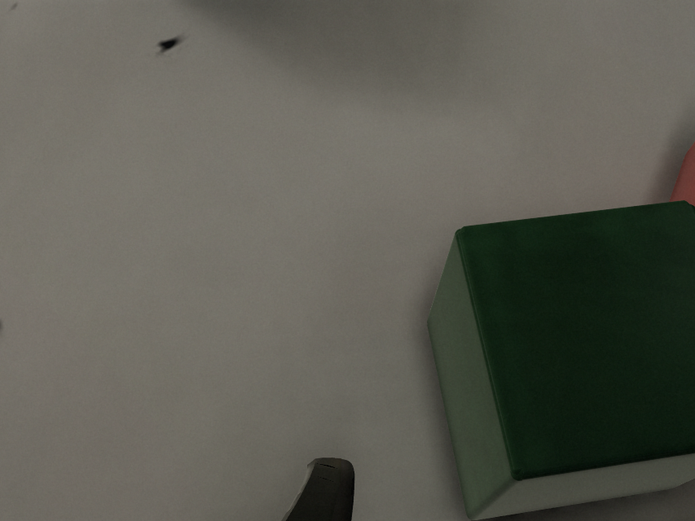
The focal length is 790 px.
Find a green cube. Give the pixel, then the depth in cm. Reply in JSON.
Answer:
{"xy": [553, 324], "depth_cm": 14.5}

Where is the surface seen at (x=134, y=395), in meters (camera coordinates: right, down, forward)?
(-0.050, 0.032, 0.188)

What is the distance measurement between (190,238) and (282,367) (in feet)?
0.141

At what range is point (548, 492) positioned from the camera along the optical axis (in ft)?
0.502

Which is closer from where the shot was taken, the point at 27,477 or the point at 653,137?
the point at 27,477

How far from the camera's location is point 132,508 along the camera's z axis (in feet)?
0.581

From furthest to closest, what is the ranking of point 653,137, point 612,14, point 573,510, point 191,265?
point 612,14 → point 653,137 → point 191,265 → point 573,510

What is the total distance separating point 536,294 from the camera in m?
0.148

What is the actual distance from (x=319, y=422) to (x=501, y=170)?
86 millimetres

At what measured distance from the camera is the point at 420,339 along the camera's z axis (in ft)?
0.645

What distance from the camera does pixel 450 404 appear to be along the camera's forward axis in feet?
0.590

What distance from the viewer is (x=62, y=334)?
0.639ft

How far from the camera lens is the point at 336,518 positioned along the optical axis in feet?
0.314

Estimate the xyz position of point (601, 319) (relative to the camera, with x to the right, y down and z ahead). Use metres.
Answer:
(0.047, 0.011, 0.146)

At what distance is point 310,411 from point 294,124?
0.270 feet

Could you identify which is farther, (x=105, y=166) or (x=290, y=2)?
(x=290, y=2)

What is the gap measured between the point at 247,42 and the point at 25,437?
0.126 meters

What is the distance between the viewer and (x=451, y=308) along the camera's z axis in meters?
0.166
